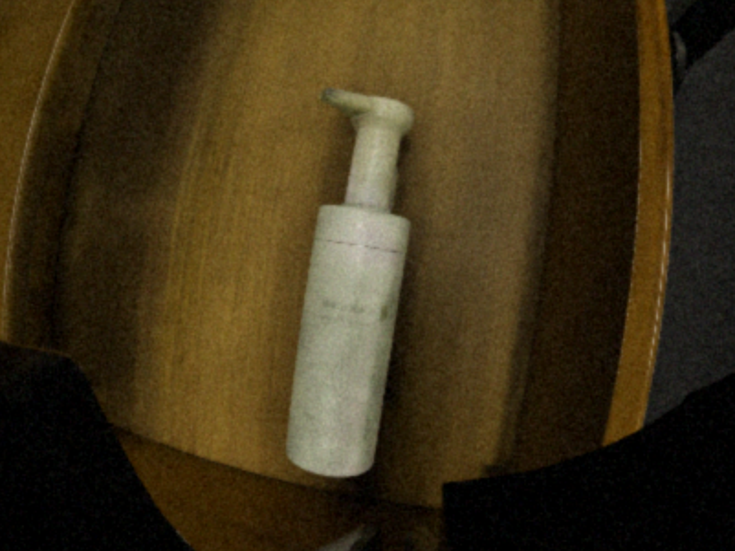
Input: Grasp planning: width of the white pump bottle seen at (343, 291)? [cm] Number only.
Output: 4.3
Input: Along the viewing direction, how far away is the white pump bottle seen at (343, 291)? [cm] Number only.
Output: 19.5
